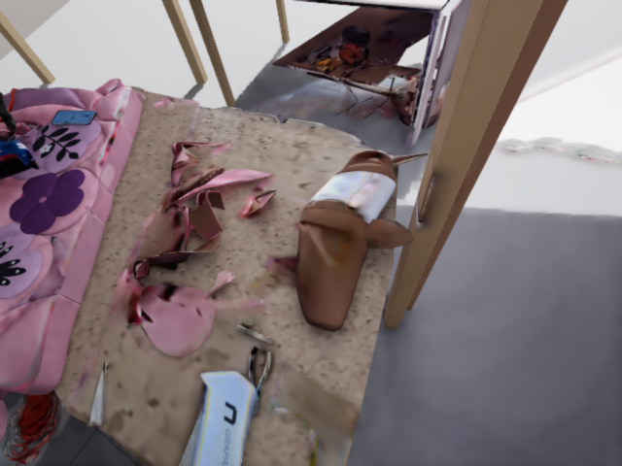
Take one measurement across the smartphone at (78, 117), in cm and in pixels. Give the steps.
Real size: about 17.2 cm
Edges: (53, 117), (95, 117)
Size in pixels = 95 - 53 = 42 px
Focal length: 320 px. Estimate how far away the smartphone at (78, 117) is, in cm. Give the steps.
Distance = focal length * real size / size in pixels = 320 * 17.2 / 42 = 131.0 cm
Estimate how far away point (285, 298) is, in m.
0.892
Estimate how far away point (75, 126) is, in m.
1.249
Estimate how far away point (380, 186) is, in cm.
96.2
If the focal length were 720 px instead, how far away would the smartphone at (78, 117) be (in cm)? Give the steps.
Distance = focal length * real size / size in pixels = 720 * 17.2 / 42 = 294.9 cm
